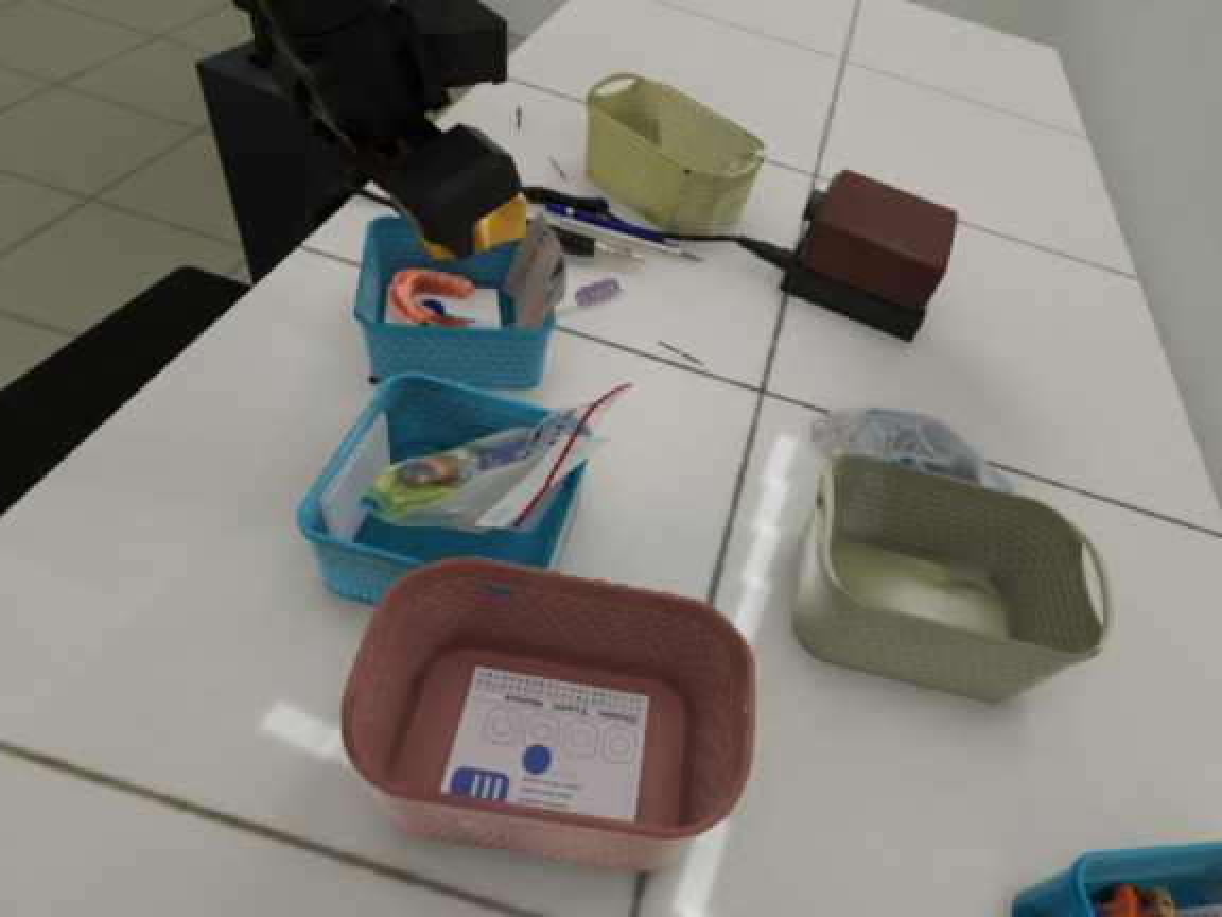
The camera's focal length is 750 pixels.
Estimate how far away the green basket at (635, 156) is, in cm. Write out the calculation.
Actual size ≈ 19.2 cm
Edge pixels: (587, 111), (744, 203)
Size in pixels = √((744 − 587)² + (203 − 111)²) = 182 px
Distance from the camera = focal length × actual size / size in pixels = 750 × 19.2 / 182 = 79.1 cm
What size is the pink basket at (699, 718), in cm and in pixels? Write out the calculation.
Actual size ≈ 20.1 cm
Edge pixels: (346, 682), (753, 745)
Size in pixels = √((753 − 346)² + (745 − 682)²) = 412 px
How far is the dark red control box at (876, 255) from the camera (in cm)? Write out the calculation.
Actual size ≈ 14.1 cm
Edge pixels: (806, 228), (941, 280)
Size in pixels = √((941 − 806)² + (280 − 228)²) = 145 px
Distance from the camera = focal length × actual size / size in pixels = 750 × 14.1 / 145 = 72.9 cm
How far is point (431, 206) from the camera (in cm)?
38.4
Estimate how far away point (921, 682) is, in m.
0.510
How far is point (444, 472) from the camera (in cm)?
49.4
